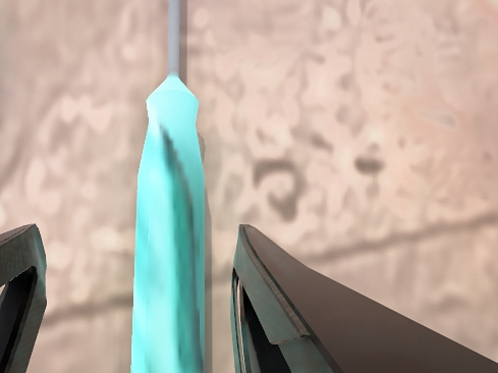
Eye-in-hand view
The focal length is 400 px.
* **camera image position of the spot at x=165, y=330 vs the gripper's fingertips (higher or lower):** lower
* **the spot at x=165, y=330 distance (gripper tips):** 4.7 cm
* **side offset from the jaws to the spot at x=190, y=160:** right 1.4 cm
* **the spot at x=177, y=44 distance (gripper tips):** 11.1 cm
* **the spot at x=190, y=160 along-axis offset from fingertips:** 5.9 cm
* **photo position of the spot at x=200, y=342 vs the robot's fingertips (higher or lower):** lower
